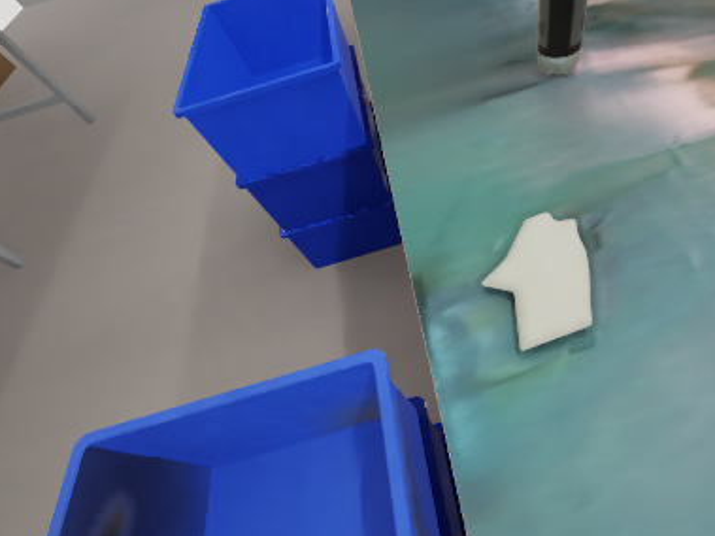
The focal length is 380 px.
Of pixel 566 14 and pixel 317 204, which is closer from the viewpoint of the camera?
pixel 566 14

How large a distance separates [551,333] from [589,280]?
0.071 m

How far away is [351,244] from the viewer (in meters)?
1.401

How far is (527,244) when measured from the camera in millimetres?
371

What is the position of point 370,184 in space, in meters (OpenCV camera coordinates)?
(0.045, -0.257, 1.186)

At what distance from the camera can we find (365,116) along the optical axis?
1149 mm

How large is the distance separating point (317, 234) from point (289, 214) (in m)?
0.124

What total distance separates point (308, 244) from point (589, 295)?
113.1 cm

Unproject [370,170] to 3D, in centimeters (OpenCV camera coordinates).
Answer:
(4.4, -28.7, 114.5)

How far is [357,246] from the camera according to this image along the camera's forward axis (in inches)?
55.60

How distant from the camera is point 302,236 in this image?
1349 mm

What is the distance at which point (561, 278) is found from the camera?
33.7cm

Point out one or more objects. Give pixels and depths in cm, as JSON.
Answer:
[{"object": "bottle", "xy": [559, 40], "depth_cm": 48.1}, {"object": "flat off-white sheet", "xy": [551, 291], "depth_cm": 33.3}]

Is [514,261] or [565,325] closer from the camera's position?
[565,325]

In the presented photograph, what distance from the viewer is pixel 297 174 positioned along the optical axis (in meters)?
1.144

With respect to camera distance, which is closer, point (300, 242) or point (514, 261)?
point (514, 261)

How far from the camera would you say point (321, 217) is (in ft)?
4.230

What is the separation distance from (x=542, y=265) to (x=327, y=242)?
1.072 metres
